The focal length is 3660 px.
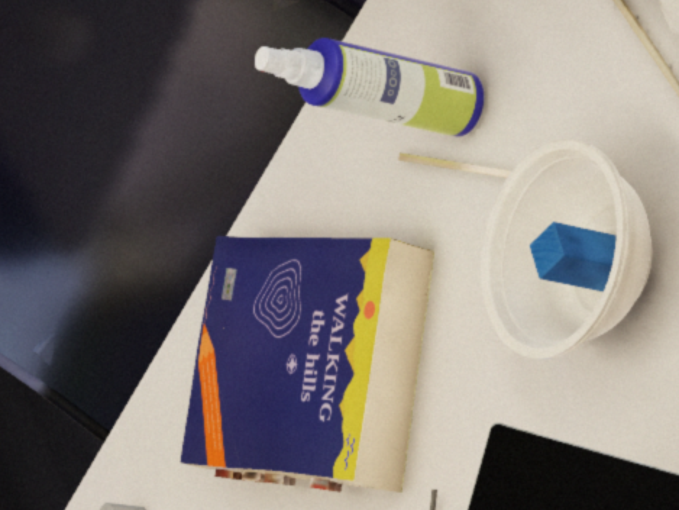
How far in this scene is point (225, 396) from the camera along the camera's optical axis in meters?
2.88

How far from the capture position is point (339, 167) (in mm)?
2881

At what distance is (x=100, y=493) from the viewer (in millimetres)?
3093

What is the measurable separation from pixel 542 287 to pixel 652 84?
0.17 meters

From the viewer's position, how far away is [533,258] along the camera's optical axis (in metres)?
2.55

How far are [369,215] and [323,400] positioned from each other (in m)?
0.16

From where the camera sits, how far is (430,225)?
9.091 ft

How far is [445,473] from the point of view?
270.8 centimetres

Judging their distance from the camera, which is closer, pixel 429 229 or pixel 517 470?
pixel 517 470

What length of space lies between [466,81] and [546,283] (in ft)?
0.65

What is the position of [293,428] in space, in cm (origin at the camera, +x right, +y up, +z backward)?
(-3.5, -13.2, -279.7)

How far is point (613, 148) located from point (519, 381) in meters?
0.18

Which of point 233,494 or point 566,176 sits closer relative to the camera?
point 566,176

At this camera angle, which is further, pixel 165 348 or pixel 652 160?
pixel 165 348

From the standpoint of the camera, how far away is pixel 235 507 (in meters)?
2.92

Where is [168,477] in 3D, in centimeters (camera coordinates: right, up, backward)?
(-14.1, -18.3, -301.1)

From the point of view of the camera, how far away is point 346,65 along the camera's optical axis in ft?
8.74
